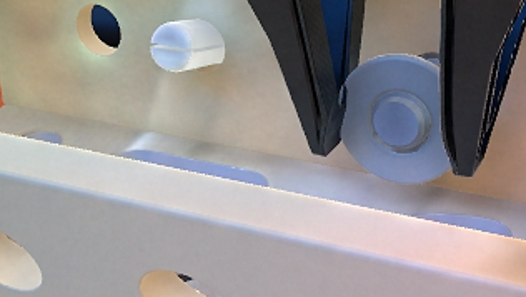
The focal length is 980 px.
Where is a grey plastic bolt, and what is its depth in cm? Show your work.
Position in the image: (388, 122)
Endpoints: (378, 98), (420, 140)
Apparent size = √((420 - 378)² + (140 - 98)²) = 59 px
Real size ≈ 1.4 cm
Depth = focal length × real size / apparent size = 980 × 1.4 / 59 = 23.3 cm
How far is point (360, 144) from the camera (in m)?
0.242
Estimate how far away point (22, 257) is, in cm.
16.8
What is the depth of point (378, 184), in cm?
27.5
